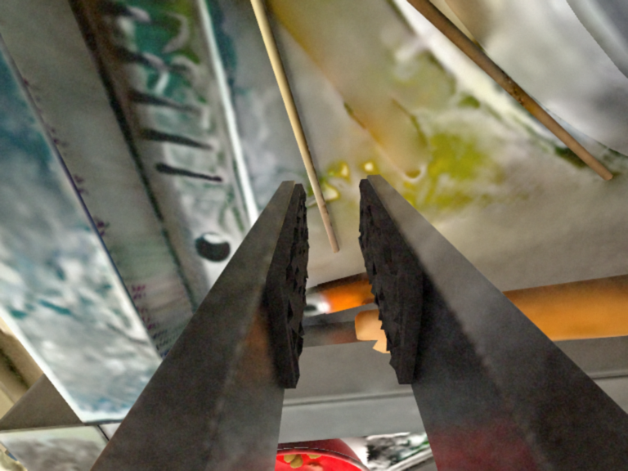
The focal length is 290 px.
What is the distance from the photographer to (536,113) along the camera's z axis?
163 mm

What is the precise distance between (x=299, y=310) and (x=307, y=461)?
35.1 centimetres

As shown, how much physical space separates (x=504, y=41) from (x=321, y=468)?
40.5 centimetres

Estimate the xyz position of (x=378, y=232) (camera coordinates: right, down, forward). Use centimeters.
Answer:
(1.3, -0.1, 5.6)

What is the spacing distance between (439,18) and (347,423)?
0.263 metres

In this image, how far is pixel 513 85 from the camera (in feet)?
0.510

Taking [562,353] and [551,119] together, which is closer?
[562,353]

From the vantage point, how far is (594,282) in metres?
0.154

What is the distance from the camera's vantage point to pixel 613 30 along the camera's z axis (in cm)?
9.7

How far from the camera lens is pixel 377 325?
18.0cm

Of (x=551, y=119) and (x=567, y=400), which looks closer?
(x=567, y=400)

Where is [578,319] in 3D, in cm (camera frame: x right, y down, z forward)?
(13.7, 4.3, 15.0)

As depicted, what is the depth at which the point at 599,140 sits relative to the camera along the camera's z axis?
6.64 inches

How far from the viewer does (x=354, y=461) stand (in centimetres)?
24.9

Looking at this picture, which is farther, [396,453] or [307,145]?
[396,453]

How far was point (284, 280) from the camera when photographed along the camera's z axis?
0.044 meters

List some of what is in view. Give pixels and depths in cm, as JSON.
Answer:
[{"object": "long chopstick", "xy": [441, 23], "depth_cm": 14.3}]

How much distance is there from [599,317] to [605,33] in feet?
0.425
